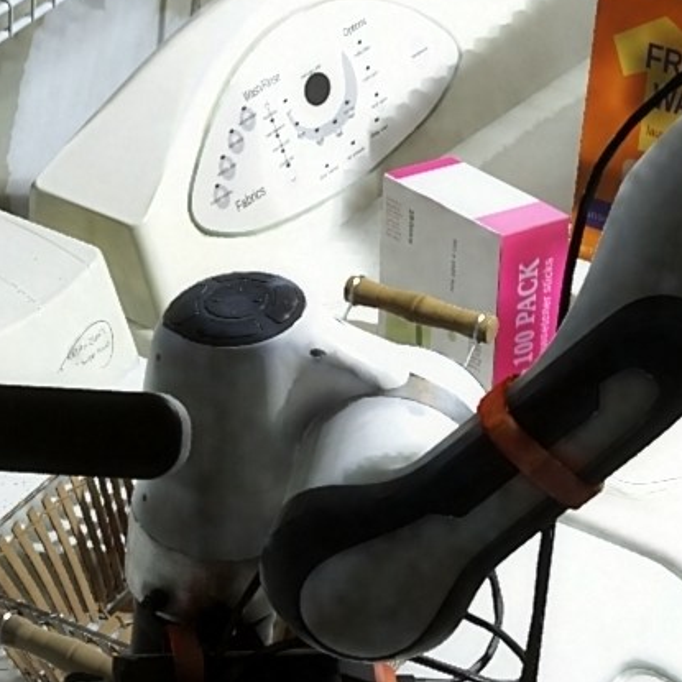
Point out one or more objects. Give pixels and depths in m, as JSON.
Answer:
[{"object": "slatted basket", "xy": [79, 649], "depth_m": 1.939}]

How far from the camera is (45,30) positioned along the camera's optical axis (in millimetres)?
2941

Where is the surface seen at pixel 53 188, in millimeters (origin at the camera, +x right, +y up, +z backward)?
(-204, 109, -2493)

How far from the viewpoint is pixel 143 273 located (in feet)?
8.10

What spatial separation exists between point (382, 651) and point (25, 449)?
516mm

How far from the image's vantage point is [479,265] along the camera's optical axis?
2.36m

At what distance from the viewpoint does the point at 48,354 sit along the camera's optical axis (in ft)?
7.80

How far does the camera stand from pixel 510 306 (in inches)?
93.38

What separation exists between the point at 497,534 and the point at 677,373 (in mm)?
118

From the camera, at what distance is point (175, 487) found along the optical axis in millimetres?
1745

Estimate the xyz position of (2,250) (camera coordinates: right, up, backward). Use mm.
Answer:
(-234, 63, -2429)

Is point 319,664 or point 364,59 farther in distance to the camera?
point 364,59

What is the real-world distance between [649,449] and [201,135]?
1.308ft

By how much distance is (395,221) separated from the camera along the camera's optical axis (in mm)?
2408

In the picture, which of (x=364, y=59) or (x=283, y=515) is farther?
(x=364, y=59)

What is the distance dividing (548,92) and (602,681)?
767 mm

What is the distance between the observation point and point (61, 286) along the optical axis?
2.40 metres
